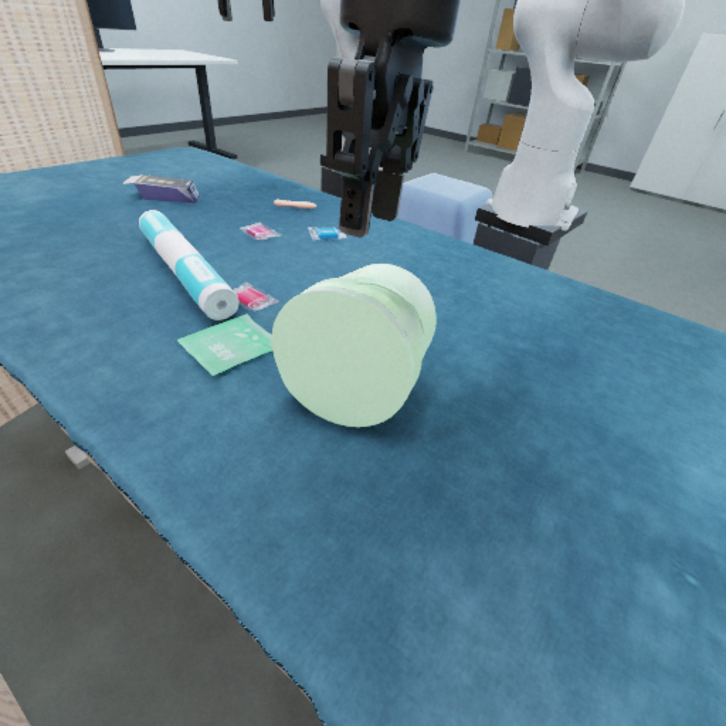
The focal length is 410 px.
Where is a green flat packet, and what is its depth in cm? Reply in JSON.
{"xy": [227, 348], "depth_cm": 49.0}
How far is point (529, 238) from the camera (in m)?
0.850
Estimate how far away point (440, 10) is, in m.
0.238
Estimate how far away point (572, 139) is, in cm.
75.4
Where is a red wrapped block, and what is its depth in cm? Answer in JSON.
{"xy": [253, 301], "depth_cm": 56.4}
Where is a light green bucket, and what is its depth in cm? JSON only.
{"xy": [399, 284], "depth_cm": 40.4}
